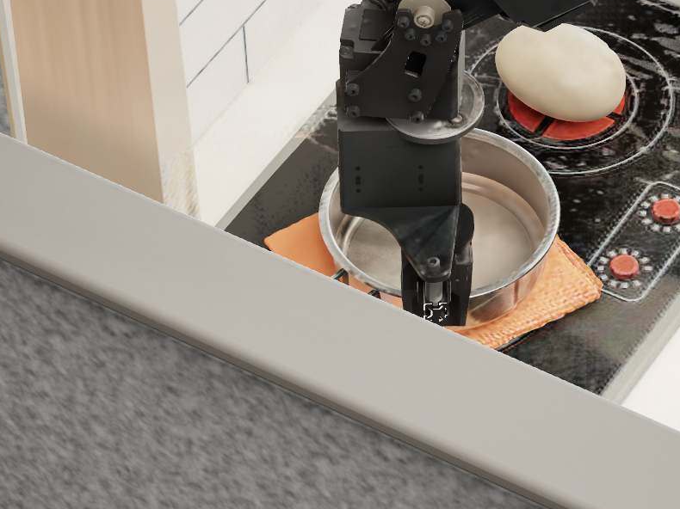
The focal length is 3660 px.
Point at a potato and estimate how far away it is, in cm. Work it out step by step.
Location: (595, 82)
Opposite edges: (501, 40), (621, 100)
Apparent size = √((621 − 501)² + (100 − 40)²) = 134 px
Real size ≈ 5.8 cm
Distance = focal length × real size ÷ apparent size = 3660 × 5.8 ÷ 134 = 158.4 cm
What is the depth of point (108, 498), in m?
1.29
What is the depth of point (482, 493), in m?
1.16
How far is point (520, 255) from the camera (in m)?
1.53
